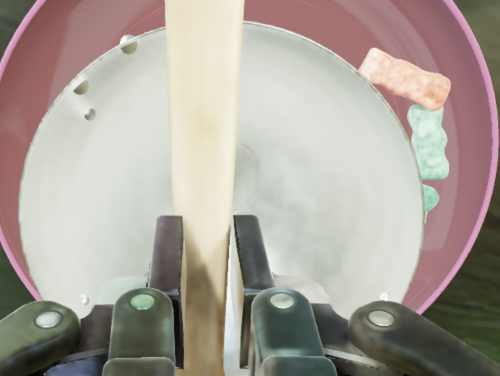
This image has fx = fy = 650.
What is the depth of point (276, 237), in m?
0.252
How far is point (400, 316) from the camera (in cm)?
12.6
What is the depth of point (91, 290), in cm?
23.2
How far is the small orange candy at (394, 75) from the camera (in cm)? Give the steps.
True size: about 3.2 cm
Edges: (362, 61), (446, 97)
Apparent size = sqrt((446 - 362)^2 + (97 - 61)^2) = 91 px
Depth = focal length * true size / apparent size = 650 * 3.2 / 91 = 22.9 cm
